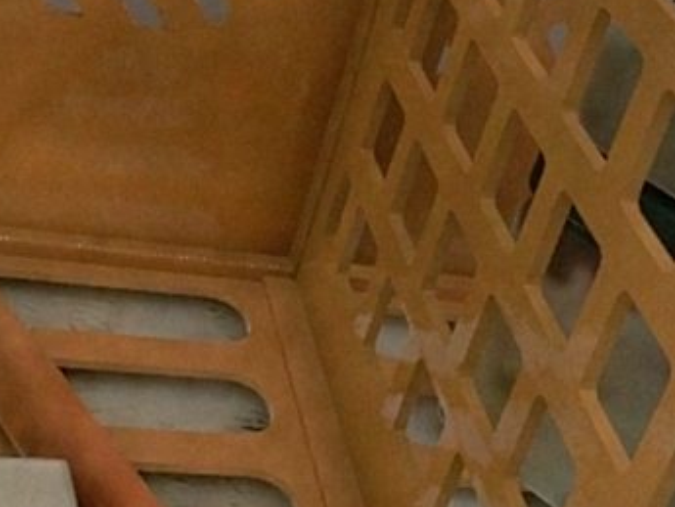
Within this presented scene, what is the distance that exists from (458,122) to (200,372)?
66mm

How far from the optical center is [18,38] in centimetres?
23.4

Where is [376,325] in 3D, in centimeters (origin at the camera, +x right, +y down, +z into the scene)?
(0.6, 1.2, 22.7)

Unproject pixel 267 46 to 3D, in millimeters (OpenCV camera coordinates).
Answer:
(-12, -35, 243)

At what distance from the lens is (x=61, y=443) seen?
0.201 m

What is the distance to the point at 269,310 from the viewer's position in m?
0.258

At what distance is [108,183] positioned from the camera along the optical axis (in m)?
0.252

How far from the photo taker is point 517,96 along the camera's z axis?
184 mm

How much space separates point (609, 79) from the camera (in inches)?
8.20

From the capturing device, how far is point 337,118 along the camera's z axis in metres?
0.249

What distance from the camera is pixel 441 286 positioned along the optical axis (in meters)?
0.275

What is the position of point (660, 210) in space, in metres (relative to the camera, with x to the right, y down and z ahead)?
(0.048, -0.006, 0.207)

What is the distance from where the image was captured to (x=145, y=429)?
0.731 ft
